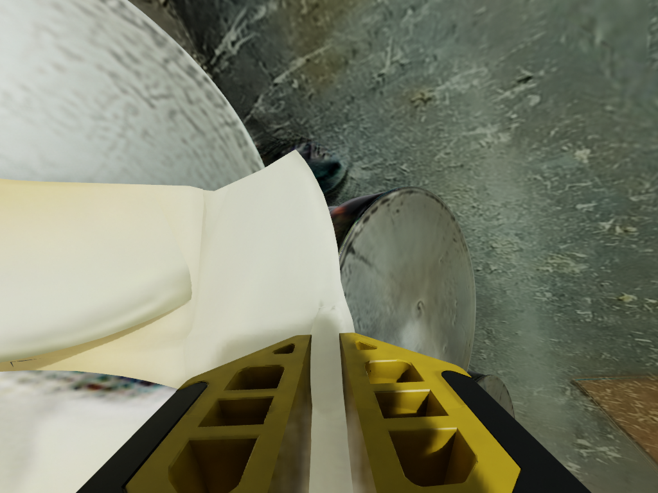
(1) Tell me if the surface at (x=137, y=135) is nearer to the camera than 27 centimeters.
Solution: Yes
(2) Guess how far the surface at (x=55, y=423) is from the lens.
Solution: 12.5 centimeters
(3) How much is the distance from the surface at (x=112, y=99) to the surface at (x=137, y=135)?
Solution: 2.6 centimeters
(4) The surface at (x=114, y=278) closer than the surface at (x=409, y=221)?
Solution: Yes
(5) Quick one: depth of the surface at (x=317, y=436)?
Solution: 10.1 centimeters
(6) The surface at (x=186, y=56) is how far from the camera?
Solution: 22.6 centimeters
